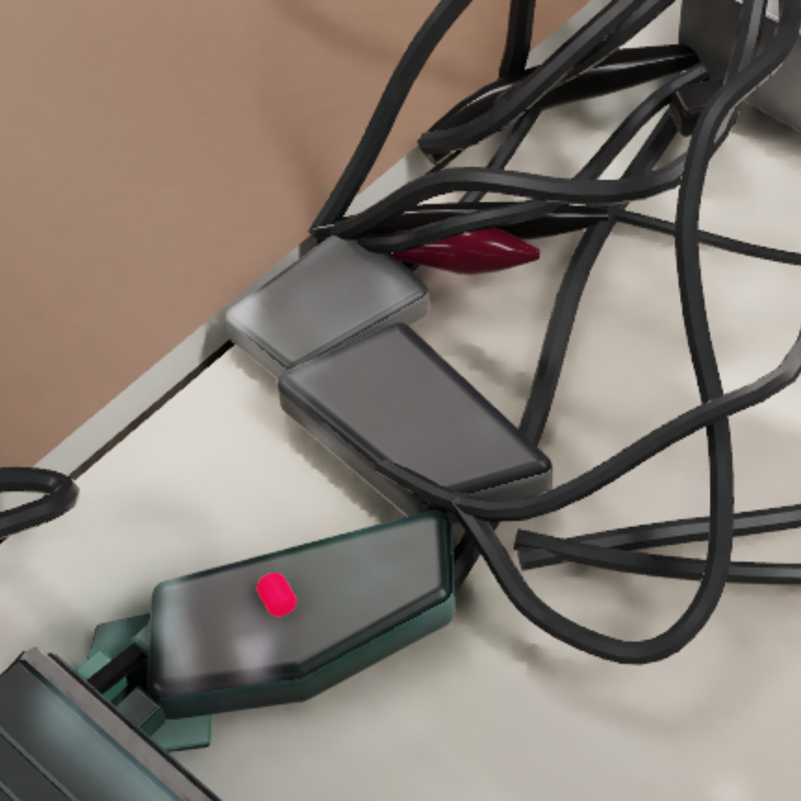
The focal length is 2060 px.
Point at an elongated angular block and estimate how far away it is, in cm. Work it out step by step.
Position in the image: (195, 648)
Edge pixels: (246, 560), (310, 698)
Span in pixels = √((310 - 246)² + (698 - 560)²) = 152 px
Actual span ≈ 3.4 cm
Distance from the camera = focal length × actual span / span in pixels = 2060 × 3.4 / 152 = 46.1 cm
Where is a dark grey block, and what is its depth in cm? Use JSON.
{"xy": [458, 444], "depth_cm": 46.7}
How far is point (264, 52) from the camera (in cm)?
55.6
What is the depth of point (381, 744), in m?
0.441
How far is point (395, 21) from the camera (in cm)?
55.9
